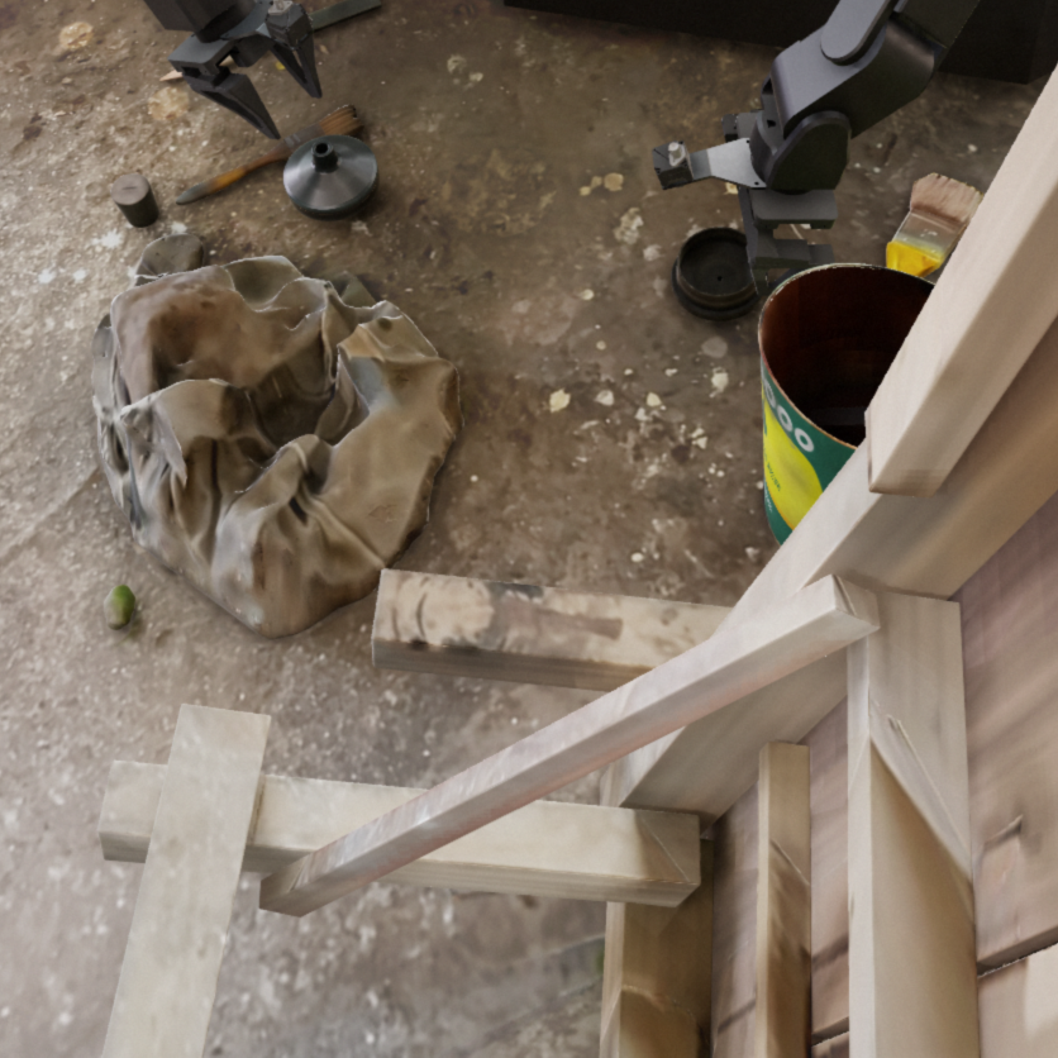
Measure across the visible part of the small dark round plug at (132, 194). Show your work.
Actual size ≈ 4.9 cm
Endpoints: (123, 176), (148, 226)
Apparent size = √((148 - 123)² + (226 - 176)²) = 56 px
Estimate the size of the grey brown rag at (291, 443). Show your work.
Actual size ≈ 30.7 cm
Endpoints: (110, 309), (418, 538)
Apparent size = √((418 - 110)² + (538 - 309)²) = 384 px
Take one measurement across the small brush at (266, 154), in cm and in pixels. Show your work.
Actual size ≈ 16.3 cm
Endpoints: (188, 188), (356, 117)
Apparent size = √((356 - 188)² + (188 - 117)²) = 182 px
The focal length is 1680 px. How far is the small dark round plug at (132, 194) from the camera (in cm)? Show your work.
Depth = focal length · actual size / apparent size = 1680 · 4.9 / 56 = 147.0 cm
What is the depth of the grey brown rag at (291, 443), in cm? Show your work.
Depth = focal length · actual size / apparent size = 1680 · 30.7 / 384 = 134.3 cm
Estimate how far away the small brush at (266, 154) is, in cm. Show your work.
Depth = focal length · actual size / apparent size = 1680 · 16.3 / 182 = 150.5 cm
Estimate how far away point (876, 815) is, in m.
0.726
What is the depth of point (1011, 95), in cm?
151.1
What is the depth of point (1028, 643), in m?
0.704
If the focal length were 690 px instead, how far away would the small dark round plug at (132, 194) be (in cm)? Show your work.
Depth = focal length · actual size / apparent size = 690 · 4.9 / 56 = 60.4 cm
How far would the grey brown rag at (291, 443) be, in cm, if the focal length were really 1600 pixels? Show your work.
Depth = focal length · actual size / apparent size = 1600 · 30.7 / 384 = 127.9 cm
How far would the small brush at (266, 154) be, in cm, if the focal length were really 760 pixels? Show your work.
Depth = focal length · actual size / apparent size = 760 · 16.3 / 182 = 68.1 cm
